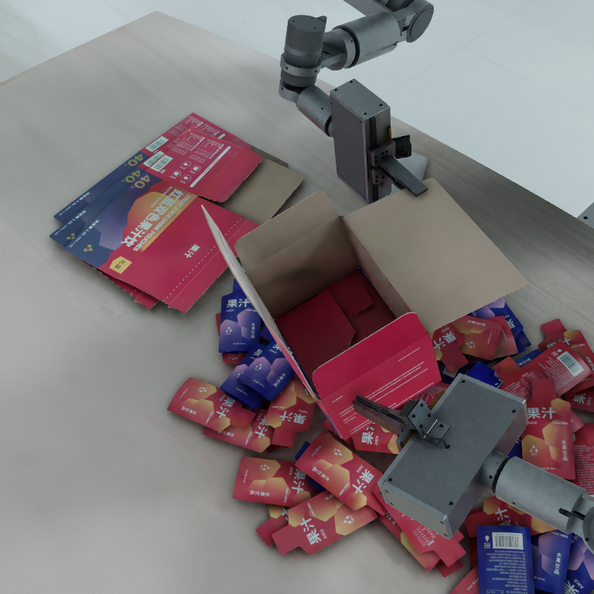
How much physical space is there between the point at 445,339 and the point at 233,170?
548 millimetres

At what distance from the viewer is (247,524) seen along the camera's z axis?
1.007 m

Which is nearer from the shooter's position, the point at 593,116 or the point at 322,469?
the point at 322,469

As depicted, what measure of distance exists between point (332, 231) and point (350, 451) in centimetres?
30.2

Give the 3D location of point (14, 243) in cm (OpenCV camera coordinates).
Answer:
(-52.8, -10.0, 138.4)

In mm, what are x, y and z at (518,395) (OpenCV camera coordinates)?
(306, 136, 1024)

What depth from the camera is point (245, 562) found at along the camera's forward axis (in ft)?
3.202

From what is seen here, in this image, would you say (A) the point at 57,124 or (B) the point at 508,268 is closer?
(B) the point at 508,268

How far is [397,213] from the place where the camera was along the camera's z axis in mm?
992

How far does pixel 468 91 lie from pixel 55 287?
1.853 meters

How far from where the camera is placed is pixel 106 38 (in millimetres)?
1773

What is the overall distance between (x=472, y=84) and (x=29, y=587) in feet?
7.470

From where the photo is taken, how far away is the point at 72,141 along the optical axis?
154.8 centimetres

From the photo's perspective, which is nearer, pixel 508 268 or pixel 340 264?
pixel 508 268

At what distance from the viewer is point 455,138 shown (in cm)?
251.8

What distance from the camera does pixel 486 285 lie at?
904 millimetres

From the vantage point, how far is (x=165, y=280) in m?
1.255
